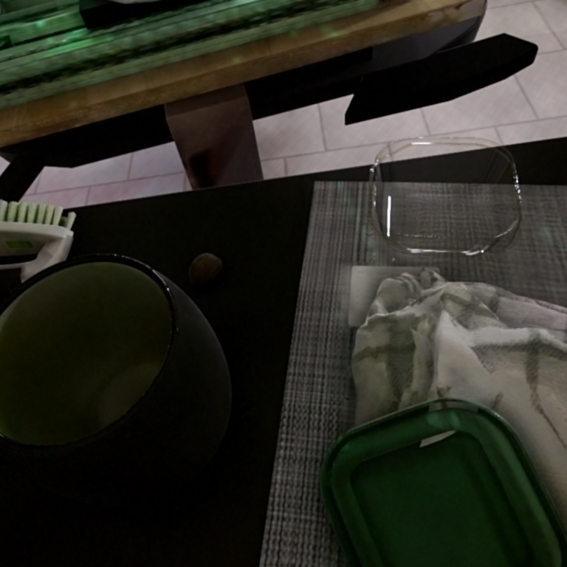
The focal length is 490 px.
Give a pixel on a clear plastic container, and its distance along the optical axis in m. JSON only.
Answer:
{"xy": [489, 219], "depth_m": 0.326}

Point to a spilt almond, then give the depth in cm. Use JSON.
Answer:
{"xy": [201, 270], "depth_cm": 32.6}

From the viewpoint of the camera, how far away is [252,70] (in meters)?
0.50

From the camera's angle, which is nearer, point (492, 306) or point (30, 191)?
point (492, 306)

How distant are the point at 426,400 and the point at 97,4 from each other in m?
0.49

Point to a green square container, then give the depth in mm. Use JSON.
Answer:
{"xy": [474, 498], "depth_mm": 210}

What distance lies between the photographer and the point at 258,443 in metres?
0.27

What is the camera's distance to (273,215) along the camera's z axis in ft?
1.17

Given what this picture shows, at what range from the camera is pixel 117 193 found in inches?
57.22

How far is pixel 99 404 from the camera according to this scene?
277 mm

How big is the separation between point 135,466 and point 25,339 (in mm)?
92

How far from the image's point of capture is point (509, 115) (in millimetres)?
1447

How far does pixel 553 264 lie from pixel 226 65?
14.29 inches

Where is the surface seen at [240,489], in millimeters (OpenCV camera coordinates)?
(-23, 109, 258)

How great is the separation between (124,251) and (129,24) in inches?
11.02

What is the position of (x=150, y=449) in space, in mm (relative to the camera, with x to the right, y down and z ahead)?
(-50, 63, 183)

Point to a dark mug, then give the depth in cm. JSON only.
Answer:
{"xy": [81, 348], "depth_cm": 26.7}

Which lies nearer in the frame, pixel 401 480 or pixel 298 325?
pixel 401 480

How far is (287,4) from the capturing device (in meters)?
0.49

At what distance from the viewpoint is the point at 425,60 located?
669 mm
